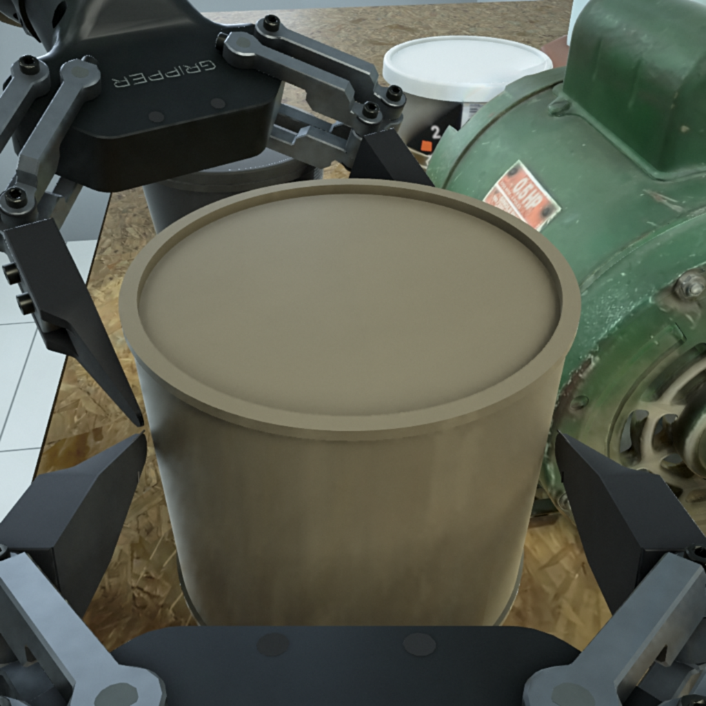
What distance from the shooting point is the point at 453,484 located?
6.04 inches

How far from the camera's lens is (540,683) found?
0.290 ft

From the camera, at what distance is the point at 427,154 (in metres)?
0.574

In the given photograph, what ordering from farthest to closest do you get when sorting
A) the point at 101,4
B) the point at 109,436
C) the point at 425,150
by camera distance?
the point at 425,150 > the point at 109,436 > the point at 101,4

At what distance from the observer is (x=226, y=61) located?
0.241 meters

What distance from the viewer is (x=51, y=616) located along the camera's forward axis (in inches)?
3.90

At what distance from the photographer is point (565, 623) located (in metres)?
0.332

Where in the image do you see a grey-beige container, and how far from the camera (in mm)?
(369, 416), 140 mm

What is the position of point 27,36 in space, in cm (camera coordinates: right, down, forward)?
(-78.6, -76.4, 183.0)

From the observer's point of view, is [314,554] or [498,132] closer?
[314,554]

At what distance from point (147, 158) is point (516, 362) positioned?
0.135 metres

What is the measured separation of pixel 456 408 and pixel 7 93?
15.3cm

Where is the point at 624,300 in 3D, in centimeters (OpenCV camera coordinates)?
(9.7, -1.9, 27.0)

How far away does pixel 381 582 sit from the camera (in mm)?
167

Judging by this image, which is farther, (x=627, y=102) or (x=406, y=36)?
(x=406, y=36)

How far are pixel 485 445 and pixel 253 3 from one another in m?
1.929

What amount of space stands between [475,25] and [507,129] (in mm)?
804

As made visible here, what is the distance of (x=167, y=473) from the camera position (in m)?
0.178
